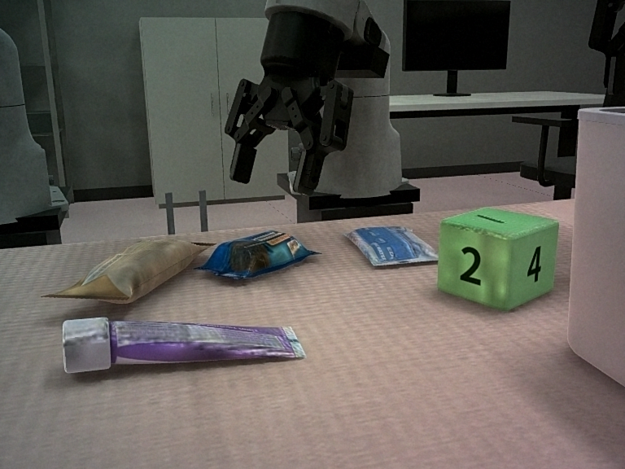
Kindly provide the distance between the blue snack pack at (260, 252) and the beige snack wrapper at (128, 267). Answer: 5.1 inches.
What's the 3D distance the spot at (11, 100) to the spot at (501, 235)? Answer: 24.0 inches.
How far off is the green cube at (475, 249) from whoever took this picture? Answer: 20.2 inches.
